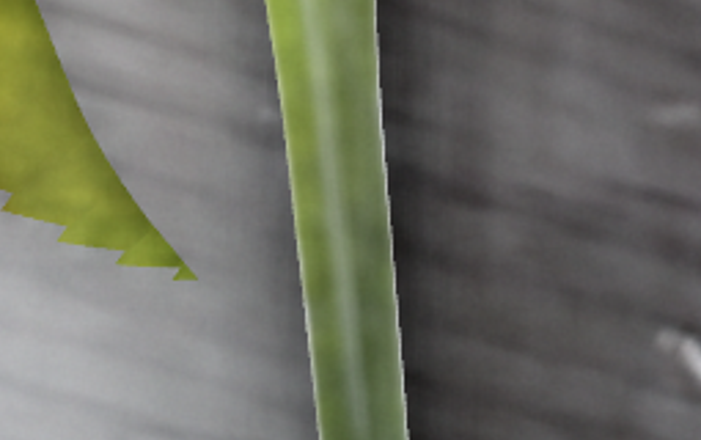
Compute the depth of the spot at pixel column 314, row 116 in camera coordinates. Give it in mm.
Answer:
81 mm
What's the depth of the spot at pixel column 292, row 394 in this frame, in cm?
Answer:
10.0 cm
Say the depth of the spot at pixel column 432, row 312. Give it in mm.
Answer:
98 mm
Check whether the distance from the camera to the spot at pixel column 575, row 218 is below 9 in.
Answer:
Yes
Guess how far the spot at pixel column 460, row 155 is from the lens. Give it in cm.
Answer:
9.5 cm
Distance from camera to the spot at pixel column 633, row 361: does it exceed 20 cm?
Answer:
No
